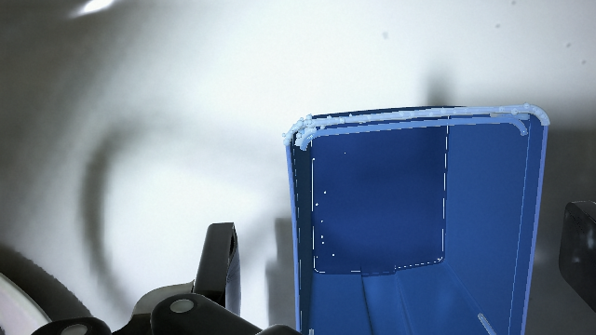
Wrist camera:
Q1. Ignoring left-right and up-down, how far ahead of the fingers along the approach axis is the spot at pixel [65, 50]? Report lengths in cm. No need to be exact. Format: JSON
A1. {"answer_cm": 2}

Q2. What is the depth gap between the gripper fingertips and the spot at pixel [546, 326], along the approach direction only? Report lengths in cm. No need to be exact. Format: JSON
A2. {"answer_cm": 2}

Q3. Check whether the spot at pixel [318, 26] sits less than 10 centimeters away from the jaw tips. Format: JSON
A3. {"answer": true}

